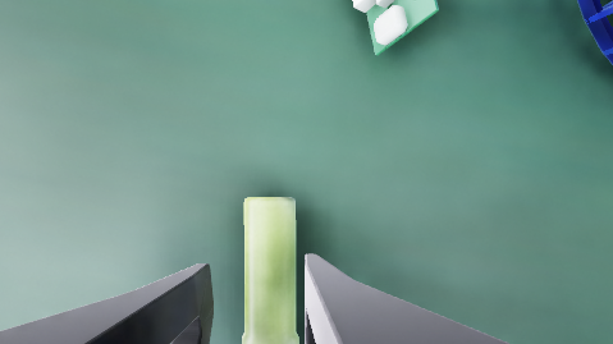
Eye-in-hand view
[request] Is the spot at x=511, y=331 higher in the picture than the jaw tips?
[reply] no
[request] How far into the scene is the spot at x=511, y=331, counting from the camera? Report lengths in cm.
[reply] 13.6
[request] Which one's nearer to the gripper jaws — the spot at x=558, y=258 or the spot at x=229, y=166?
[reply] spot at x=229, y=166
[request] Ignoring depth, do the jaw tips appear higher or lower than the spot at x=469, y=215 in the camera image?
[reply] lower
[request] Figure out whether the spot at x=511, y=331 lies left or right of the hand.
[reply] right
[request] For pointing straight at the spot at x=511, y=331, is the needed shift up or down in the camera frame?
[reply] down
